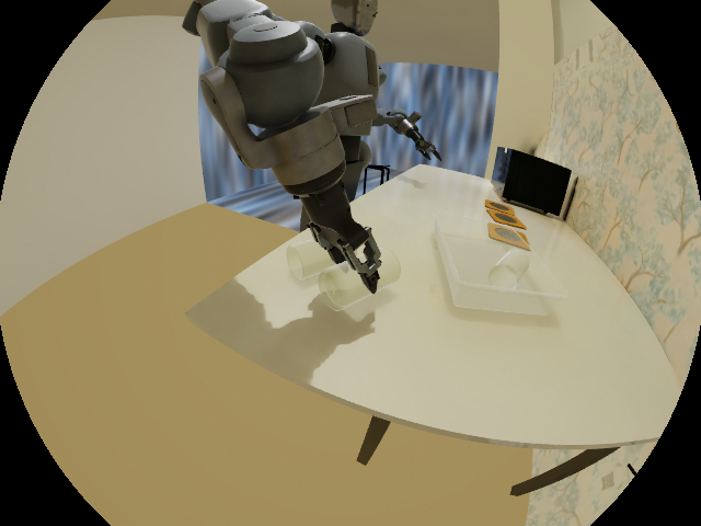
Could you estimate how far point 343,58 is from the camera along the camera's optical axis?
559 millimetres

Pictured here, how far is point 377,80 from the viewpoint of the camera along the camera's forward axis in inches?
26.63

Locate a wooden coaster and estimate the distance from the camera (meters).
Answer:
(496, 218), 0.798 meters

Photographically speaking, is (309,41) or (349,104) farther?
(349,104)

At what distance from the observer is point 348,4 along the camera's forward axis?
487 mm

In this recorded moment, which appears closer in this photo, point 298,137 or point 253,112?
point 253,112

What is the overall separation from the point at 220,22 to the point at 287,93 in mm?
130

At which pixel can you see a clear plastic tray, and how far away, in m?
[463, 269], 0.485 m

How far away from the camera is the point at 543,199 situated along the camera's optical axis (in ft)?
3.17

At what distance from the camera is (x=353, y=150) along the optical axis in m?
0.80

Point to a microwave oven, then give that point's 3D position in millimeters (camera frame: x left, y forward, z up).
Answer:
(508,178), at (-805, 1016, 432)

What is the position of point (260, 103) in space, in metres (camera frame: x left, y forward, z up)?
(0.068, 0.148, 0.120)

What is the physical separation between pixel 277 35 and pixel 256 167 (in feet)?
0.36

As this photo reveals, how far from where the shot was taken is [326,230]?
29.4 centimetres

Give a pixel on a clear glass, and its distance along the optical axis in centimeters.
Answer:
(349,289), 32.3 centimeters

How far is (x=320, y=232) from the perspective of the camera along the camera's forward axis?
0.31 m

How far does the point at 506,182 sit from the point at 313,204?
47.29 inches

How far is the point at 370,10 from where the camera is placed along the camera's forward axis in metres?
0.50

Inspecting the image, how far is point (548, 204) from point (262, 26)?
1394mm

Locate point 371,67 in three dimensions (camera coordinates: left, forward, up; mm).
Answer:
(-71, 628, 645)

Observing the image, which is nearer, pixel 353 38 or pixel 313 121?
pixel 313 121
